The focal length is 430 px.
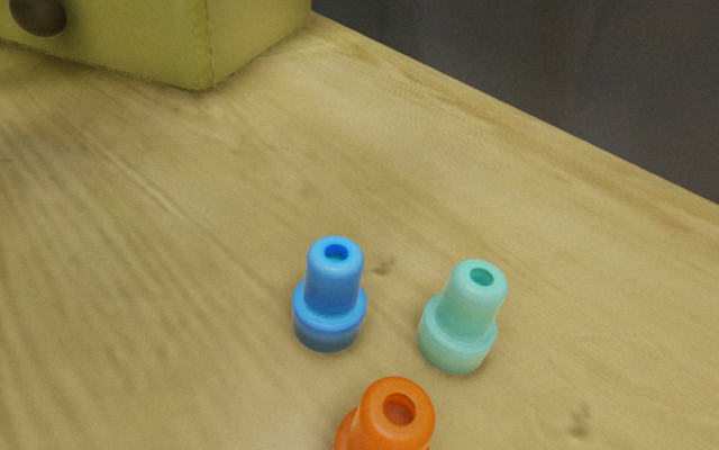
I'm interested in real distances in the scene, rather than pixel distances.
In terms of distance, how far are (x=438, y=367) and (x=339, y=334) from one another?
1.48 inches

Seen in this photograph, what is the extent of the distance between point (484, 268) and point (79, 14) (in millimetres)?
289

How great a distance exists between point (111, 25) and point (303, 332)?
240mm

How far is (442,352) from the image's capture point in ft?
0.473

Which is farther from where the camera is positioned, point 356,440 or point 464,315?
point 464,315

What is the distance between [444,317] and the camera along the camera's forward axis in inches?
5.57

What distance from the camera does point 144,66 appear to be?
0.902 ft

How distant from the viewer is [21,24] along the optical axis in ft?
0.821

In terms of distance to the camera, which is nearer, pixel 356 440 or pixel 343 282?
pixel 356 440

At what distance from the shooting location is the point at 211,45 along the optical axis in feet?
0.878

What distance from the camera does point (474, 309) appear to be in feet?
0.432

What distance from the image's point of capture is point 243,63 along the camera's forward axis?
313 millimetres

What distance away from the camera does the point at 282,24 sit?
0.358 m

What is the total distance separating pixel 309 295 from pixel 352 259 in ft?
0.064

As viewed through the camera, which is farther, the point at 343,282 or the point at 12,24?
the point at 12,24

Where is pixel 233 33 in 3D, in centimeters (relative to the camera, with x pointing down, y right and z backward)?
(-13.0, -8.5, -28.8)

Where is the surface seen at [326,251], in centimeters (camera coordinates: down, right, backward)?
(0.9, -1.1, -13.8)

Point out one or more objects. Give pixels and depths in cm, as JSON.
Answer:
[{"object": "teal stepped cylinder", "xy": [478, 286], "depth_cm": 13.1}, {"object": "blue stepped cylinder", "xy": [327, 296], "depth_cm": 13.4}]
